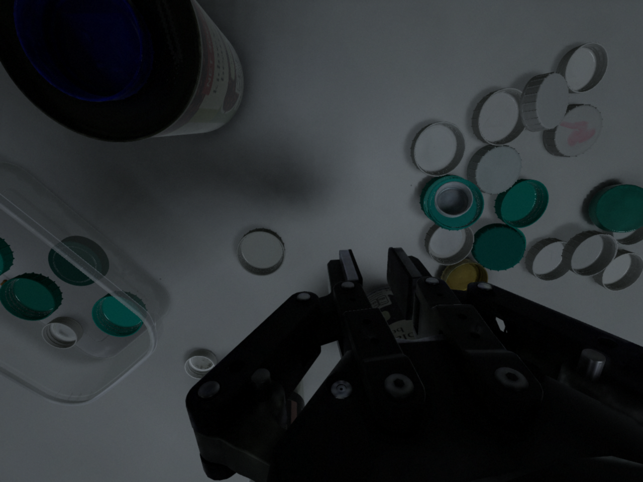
Taking 31 centimeters as the threshold, is the white cap seen at column 505, row 122 beyond it from the camera? Write 1 for yes and 0 for no.
=> 0
Given 12 centimeters, is the green cap seen at column 515, row 207 nearer the camera than that? Write 1 for yes and 0 for no.
=> 0
What's the z-distance of the surface at column 634, row 190 from the camera (cm)?
=> 25.7 centimeters
With the surface at column 324, row 430 as zero, what's the depth of the surface at column 133, row 49 (cm)?
=> 4.9 centimeters
